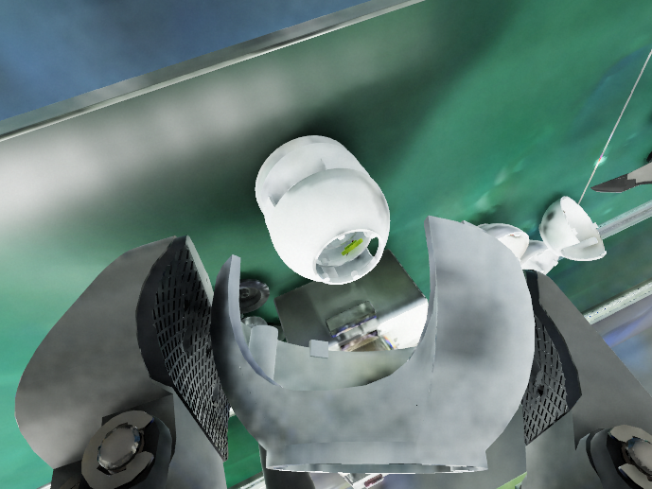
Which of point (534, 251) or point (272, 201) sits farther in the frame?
point (534, 251)

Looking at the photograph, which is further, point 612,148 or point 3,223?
point 612,148

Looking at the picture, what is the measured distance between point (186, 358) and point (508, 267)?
6.4 cm

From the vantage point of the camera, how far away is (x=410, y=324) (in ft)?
0.952

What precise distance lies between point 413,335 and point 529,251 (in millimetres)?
189

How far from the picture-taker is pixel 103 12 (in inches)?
30.30

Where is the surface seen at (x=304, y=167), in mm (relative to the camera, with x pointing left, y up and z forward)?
(13, 46, 196)

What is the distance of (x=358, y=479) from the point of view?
31.8 cm

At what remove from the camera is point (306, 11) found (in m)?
0.913

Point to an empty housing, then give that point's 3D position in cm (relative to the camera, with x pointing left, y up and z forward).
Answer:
(404, 412), at (-1.2, -2.5, 5.1)

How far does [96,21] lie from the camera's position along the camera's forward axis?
775 mm

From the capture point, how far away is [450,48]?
21.3 centimetres

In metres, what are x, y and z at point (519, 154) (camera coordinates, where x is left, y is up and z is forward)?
(-0.180, 0.084, 0.307)

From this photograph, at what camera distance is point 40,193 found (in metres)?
0.183

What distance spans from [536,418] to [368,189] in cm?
13.4

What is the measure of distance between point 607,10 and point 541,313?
293 millimetres

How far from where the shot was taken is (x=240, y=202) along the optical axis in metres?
0.233

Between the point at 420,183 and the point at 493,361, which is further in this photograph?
the point at 420,183
